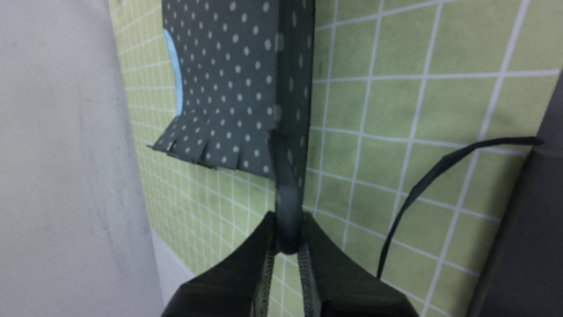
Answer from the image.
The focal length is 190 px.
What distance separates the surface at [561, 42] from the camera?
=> Maybe 0.106 m.
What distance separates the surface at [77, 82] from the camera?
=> Maybe 0.501 m.
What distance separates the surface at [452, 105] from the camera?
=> Maybe 0.138 m.
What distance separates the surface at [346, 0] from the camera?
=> Maybe 0.167 m.
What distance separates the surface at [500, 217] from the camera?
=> Maybe 0.134 m.
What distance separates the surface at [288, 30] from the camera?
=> Maybe 0.107 m.
